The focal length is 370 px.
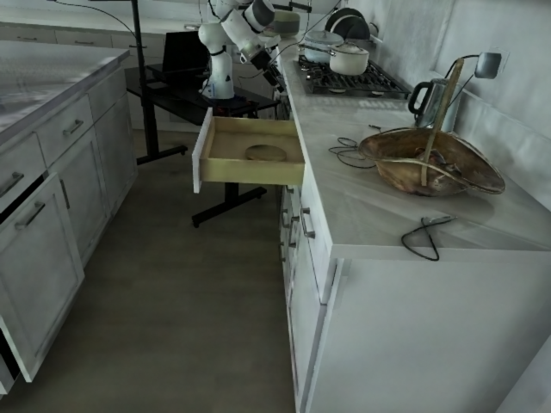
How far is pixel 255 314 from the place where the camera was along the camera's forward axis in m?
1.836

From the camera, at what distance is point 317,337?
1054mm

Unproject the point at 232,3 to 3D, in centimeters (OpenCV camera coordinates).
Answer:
(-21.0, -100.3, 184.5)

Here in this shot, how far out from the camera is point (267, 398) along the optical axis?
4.858 ft

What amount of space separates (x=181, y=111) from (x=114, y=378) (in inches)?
52.70

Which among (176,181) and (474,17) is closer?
(474,17)

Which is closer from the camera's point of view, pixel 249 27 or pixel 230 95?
pixel 249 27

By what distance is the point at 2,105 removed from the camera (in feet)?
4.473

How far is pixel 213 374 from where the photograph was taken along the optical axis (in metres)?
1.550

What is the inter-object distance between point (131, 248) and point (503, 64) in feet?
6.518

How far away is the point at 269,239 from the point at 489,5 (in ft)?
5.220

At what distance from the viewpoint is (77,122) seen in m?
1.691

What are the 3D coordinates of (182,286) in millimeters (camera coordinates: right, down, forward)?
(-487, 420, 1953)

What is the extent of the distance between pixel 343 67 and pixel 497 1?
2.536 feet

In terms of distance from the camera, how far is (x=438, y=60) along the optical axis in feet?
5.582

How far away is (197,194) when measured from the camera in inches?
108.19

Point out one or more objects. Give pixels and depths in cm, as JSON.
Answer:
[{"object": "door", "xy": [307, 331], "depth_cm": 120.0}, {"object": "lid", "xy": [331, 38], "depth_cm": 225.4}, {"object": "brown basket", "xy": [412, 181], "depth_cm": 100.7}]
